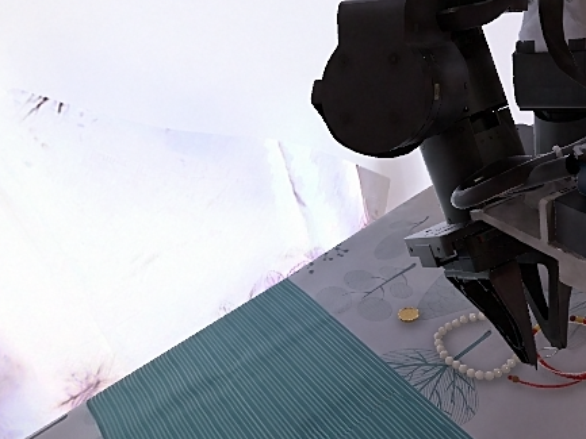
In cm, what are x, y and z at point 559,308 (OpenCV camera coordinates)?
(16.2, 5.5, 37.5)

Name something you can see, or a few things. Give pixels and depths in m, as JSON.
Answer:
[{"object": "red cord bracelet", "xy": [575, 326], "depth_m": 0.514}, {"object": "white pearl bracelet", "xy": [437, 342], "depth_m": 0.539}]

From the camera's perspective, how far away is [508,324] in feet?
1.292

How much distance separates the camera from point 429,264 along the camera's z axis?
37.6 cm

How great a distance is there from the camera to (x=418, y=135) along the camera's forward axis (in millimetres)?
314

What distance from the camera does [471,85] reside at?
35.9cm

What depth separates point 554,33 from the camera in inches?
10.22

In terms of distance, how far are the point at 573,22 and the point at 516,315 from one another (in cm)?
32.3

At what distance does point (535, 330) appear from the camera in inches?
20.29

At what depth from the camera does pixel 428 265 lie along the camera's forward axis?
1.244 feet

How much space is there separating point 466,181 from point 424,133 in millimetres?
50

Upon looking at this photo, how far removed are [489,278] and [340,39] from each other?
155mm

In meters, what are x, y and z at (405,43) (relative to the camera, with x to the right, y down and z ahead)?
(0.051, -0.079, 0.294)

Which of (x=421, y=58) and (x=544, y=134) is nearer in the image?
(x=421, y=58)

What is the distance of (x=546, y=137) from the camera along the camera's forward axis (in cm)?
65.7

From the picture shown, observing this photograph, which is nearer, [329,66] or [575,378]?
[329,66]

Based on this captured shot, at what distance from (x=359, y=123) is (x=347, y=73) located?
0.080 feet

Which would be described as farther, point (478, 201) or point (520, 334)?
point (520, 334)
